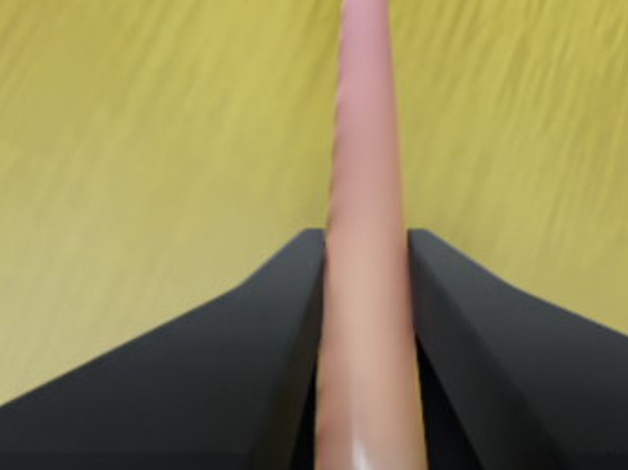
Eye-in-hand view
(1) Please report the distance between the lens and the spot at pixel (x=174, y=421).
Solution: About 6.3 centimeters
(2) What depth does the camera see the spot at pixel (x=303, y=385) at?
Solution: About 9.1 centimeters
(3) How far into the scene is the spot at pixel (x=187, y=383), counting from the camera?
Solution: About 7.0 centimeters
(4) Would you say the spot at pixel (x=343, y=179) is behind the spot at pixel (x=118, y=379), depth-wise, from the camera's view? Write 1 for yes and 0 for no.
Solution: 1
